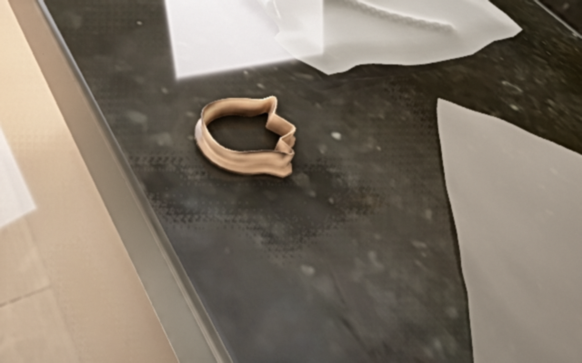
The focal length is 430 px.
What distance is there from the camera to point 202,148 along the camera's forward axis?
211 mm

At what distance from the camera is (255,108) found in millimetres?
233

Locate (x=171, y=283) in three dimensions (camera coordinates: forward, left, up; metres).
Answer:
(0.187, 0.052, -0.045)

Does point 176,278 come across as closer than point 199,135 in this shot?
Yes

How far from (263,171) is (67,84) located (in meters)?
0.13

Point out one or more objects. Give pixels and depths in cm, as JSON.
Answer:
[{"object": "tan tulip cookie cutter", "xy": [213, 152], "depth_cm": 21.0}]

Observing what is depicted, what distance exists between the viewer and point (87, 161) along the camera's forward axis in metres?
0.27

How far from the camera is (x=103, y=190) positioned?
25.3cm

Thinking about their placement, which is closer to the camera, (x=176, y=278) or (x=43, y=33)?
(x=176, y=278)

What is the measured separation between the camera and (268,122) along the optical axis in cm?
23.2

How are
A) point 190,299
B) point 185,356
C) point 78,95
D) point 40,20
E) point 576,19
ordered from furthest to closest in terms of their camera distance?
point 576,19 > point 40,20 > point 78,95 > point 185,356 > point 190,299

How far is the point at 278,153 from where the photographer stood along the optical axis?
212 mm

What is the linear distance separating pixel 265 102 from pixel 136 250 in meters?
0.10

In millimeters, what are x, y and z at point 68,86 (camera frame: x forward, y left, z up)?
(243, 126, 54)

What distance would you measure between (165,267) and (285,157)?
77mm

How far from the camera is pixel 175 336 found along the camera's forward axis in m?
0.21

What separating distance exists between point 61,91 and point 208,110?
11.5cm

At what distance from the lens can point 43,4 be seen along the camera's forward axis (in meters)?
0.24
